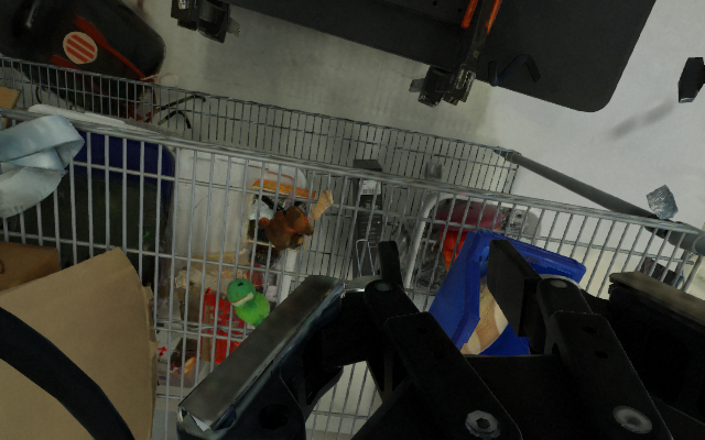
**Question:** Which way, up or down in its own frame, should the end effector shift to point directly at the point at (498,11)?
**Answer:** up

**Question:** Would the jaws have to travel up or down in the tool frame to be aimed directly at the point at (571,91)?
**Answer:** up

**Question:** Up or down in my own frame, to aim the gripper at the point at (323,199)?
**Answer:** down

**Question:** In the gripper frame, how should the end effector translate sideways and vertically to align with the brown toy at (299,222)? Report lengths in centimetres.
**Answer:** left: 10.6 cm, down: 9.3 cm

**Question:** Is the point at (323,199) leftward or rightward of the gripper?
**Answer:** left

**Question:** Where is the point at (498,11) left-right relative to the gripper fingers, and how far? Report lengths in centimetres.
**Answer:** right: 10.1 cm

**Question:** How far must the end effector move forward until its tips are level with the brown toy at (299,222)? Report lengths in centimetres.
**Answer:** 30.3 cm

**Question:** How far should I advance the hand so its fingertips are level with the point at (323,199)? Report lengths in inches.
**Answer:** 12.9 in

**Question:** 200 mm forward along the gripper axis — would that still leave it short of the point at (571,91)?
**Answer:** yes

